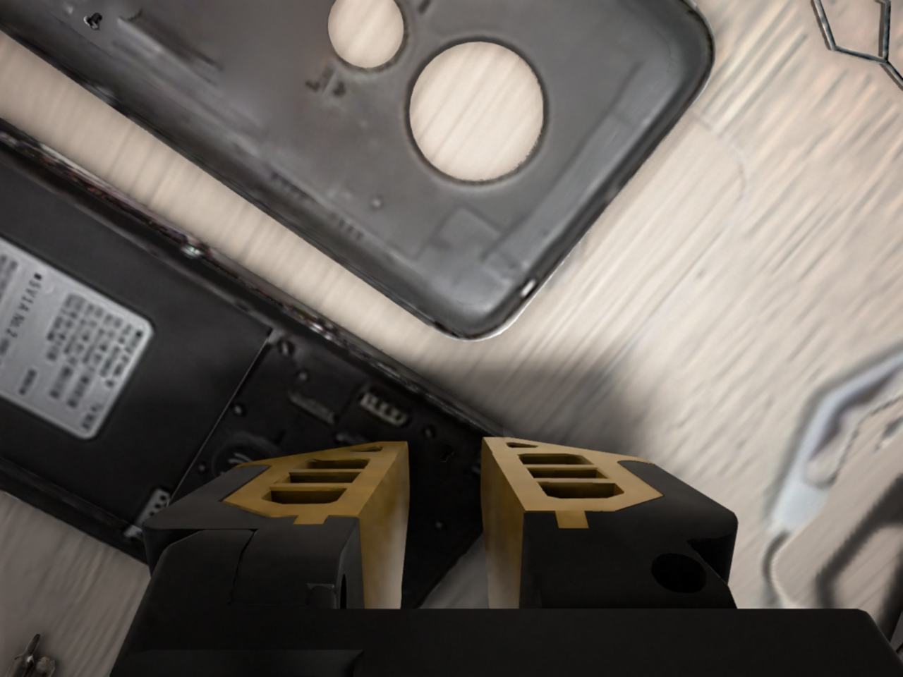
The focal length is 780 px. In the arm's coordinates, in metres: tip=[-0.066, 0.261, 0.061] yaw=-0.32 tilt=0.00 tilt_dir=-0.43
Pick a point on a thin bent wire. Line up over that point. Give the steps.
Thin bent wire: pixel (886, 37)
Where the gripper would land: (447, 456)
Error right in the picture ≈ 0.076 m
Error up in the picture ≈ 0.082 m
Picture right, in the arm's axes = (cos(yaw), sin(yaw)) = (cos(-0.32), sin(-0.32)) = (0.949, -0.315)
Picture up, in the arm's axes = (-sin(yaw), cos(yaw)) = (0.315, 0.949)
Move = error right * picture right + error up * picture up = 0.076 * (0.949, -0.315) + 0.082 * (0.315, 0.949) = (0.098, 0.054) m
Goal = tip + move = (-0.066, 0.261) + (0.098, 0.054) = (0.032, 0.315) m
Length of the move = sqrt(0.098^2 + 0.054^2) = 0.112 m
Already lined up (within 0.02 m)? 0.112 >= 0.02, so no
